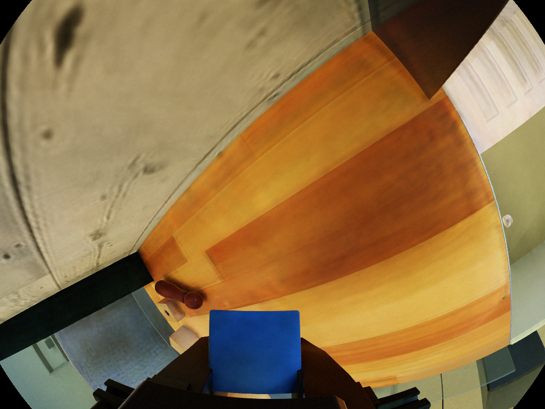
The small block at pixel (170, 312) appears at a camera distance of 0.22m.
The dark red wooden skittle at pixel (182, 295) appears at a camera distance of 0.20m.
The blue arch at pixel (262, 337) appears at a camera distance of 0.06m.
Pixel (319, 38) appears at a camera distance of 0.07m.
